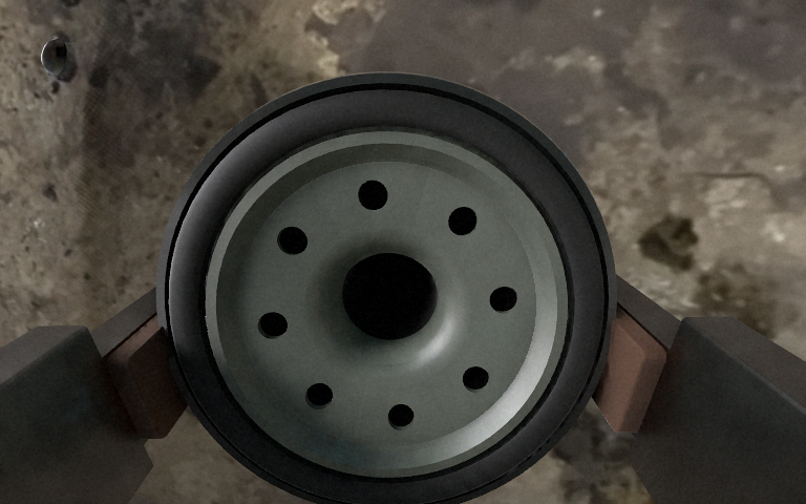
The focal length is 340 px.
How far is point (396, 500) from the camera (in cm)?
5.3
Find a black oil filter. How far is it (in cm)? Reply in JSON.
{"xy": [416, 350], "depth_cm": 5.6}
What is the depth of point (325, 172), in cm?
4.7
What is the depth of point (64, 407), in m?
0.04
